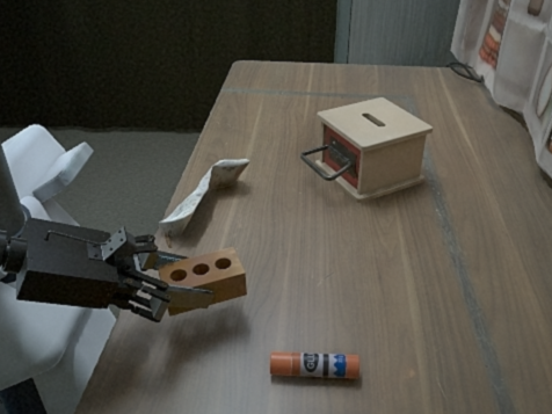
Please report the distance between the lens and the orange glue stick seen at x=324, y=365. [inches] Reply in plain English.
Answer: Approximately 25.0 inches.
Tell me the distance from the viewpoint to the red fronted drawer seen at x=346, y=164. [inches] Reply in plain English.
Answer: It's roughly 37.4 inches from the lens.
nearer the camera? the brown block seen at x=197, y=271 or the wooden box seen at x=405, y=143
Reply in plain English.
Answer: The brown block is closest.
From this vantage point, how far off is the point at x=353, y=386, in inches? Reply in plain English.
Answer: Close to 25.2 inches.
The white speckled case seen at x=179, y=222 or the point at x=462, y=136: which one is farther away from the camera? Reply in plain English.
Answer: The point at x=462, y=136, I'd say.
is the point at x=385, y=85 nearer to camera compared to the point at x=345, y=262
(yes/no)
Answer: No
Tell me which of the point at x=37, y=382 and the point at x=390, y=368 sits nearer to the lens. Reply in plain English.
Answer: The point at x=390, y=368 sits closer.
Distance of the point at x=334, y=396 from the lens, in inches? Reply in plain English.
Answer: Close to 24.8 inches.
